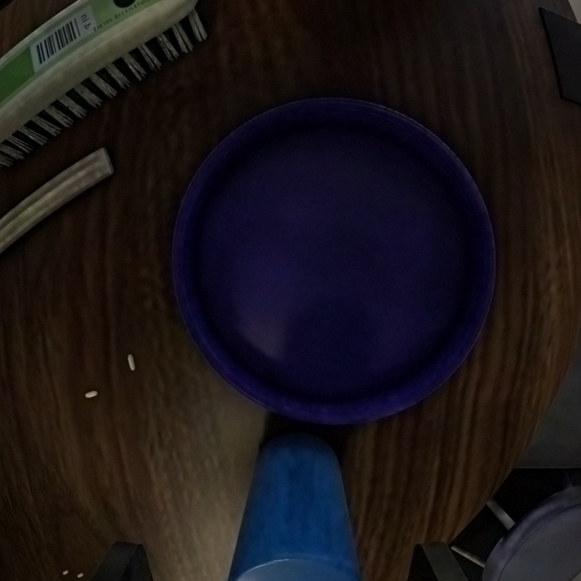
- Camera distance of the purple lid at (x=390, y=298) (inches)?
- 4.4 inches.
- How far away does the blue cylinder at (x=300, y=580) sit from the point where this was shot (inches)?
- 2.2 inches.
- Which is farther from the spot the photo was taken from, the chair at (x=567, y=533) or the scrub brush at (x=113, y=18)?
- The chair.
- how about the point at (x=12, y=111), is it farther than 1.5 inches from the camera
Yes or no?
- Yes.
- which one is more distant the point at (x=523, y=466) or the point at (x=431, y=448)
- The point at (x=523, y=466).
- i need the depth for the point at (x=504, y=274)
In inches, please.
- 4.5 inches.
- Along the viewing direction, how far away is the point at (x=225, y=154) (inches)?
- 4.0 inches.
